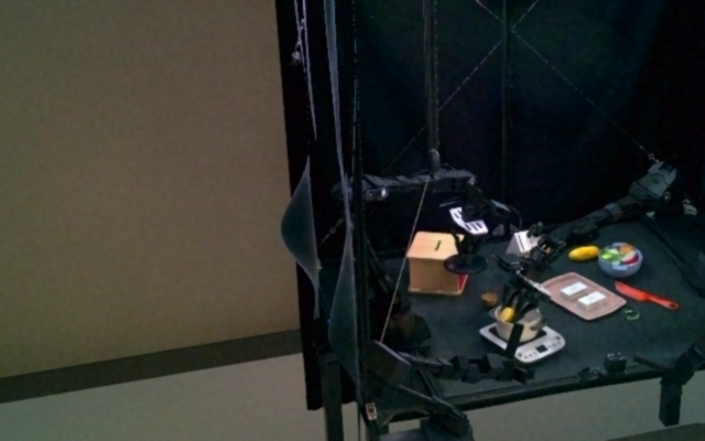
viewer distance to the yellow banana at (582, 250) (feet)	11.6
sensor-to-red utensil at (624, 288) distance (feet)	11.1
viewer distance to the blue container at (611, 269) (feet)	11.2
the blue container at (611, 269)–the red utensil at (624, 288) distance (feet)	0.2
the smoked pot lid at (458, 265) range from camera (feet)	10.6
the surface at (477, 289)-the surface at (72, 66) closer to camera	surface at (477, 289)
